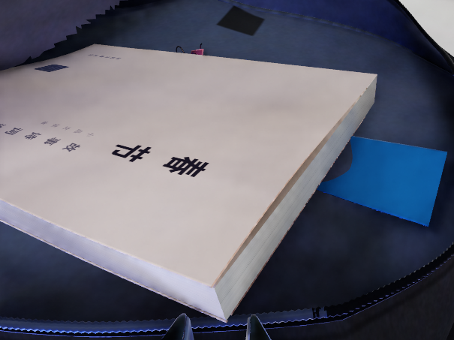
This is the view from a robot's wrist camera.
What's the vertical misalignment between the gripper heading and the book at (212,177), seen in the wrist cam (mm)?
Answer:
16 up
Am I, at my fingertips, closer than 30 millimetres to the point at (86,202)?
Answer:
no
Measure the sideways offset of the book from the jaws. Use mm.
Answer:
6 to the left
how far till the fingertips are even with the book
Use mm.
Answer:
51
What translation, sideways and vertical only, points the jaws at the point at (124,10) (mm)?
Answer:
114 to the left / 40 up
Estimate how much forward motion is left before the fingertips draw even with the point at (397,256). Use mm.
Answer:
62
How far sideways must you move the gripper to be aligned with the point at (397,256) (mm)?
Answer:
65 to the right
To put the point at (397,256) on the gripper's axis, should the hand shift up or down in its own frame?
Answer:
down
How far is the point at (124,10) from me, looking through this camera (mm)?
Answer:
403
